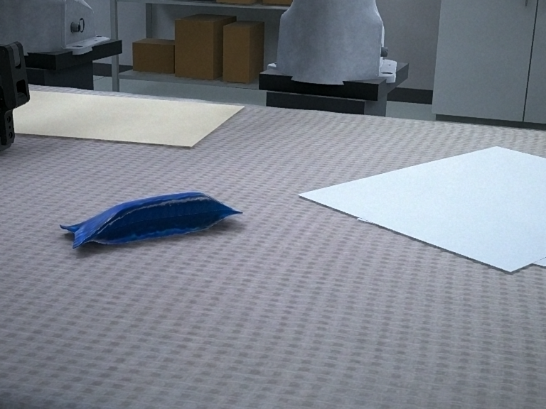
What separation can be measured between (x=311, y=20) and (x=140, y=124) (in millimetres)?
322

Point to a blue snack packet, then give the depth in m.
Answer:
(156,224), 0.623 m

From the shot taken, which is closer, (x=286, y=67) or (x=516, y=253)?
(x=516, y=253)

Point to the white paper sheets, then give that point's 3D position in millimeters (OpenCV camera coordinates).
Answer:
[457,210], at (151, 5, 708)

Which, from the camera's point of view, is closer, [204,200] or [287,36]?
[204,200]

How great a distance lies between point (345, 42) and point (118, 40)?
48.6 cm

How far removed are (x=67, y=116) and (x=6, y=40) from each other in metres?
0.404

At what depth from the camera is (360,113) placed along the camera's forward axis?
1160 millimetres

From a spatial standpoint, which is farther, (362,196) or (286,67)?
(286,67)

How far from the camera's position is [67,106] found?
1.048m

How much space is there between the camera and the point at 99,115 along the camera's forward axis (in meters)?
1.004

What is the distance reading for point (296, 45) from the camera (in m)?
1.185

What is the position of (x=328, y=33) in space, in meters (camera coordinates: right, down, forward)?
(0.074, -0.229, 1.158)

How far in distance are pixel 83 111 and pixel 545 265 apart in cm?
60.8

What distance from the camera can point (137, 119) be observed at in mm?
989

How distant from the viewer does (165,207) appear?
2.057 ft

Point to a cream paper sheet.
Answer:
[148,114]

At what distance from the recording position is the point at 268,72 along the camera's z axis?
121.1 cm

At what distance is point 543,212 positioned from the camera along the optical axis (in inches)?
27.94

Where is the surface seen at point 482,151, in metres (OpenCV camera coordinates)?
(0.217, -0.055, 0.897)
